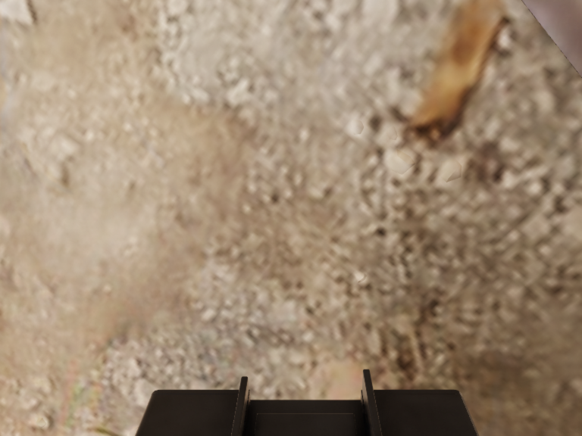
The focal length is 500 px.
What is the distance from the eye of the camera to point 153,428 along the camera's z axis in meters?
0.09

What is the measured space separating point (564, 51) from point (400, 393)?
0.296ft

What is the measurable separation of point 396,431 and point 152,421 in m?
0.05

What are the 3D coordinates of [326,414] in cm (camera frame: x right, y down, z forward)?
(0.7, 3.9, 9.9)

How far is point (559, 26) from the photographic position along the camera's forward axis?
121 mm

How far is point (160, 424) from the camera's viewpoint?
95mm

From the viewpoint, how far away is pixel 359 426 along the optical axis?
0.10 m

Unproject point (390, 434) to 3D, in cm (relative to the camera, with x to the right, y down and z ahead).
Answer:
(1.8, 3.9, 9.1)

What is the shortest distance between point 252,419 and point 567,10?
11.7 centimetres

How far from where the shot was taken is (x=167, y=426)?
94mm

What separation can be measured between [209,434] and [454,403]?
0.05 metres

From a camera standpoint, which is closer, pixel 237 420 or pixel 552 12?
pixel 237 420

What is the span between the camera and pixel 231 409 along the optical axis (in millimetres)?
98

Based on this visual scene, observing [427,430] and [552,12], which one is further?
[552,12]

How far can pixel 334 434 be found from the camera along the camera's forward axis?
0.09 metres

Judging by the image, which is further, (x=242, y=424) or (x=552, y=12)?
(x=552, y=12)

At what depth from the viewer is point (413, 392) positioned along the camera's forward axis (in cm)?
10.1

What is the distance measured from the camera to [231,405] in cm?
9.9

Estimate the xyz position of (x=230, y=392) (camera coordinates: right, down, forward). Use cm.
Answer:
(-1.2, 3.6, 10.3)
